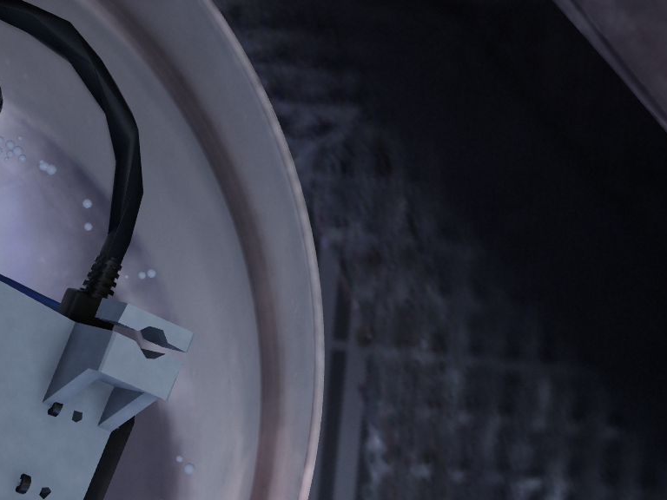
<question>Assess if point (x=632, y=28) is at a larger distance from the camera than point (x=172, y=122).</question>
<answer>No</answer>
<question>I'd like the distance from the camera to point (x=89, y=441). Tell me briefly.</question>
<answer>About 27.3 inches.</answer>
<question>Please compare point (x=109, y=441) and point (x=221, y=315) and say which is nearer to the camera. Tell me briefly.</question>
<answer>Point (x=109, y=441), it seems.</answer>
